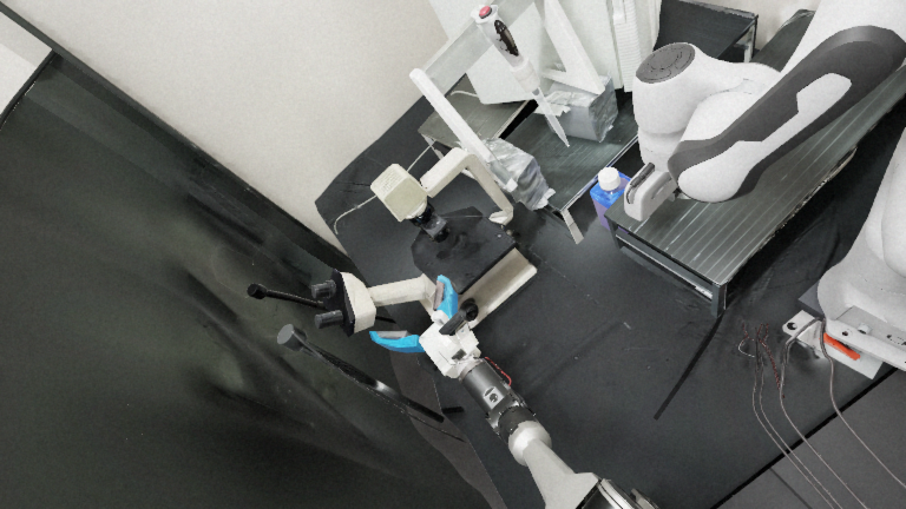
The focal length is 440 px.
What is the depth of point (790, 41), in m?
0.87
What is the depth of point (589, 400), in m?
0.87
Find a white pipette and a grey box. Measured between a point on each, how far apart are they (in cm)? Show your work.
White pipette: at (485, 13), depth ≈ 68.8 cm
Grey box: at (505, 172), depth ≈ 83.5 cm
Difference in the image plane ≈ 22.7 cm
Depth difference = 83.5 - 68.8 = 14.7 cm
Distance = sqrt(difference in the image plane^2 + depth difference^2) = sqrt(22.7^2 + 14.7^2) = 27.0 cm
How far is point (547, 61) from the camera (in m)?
0.95
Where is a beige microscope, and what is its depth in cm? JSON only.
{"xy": [448, 248], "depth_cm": 97.8}
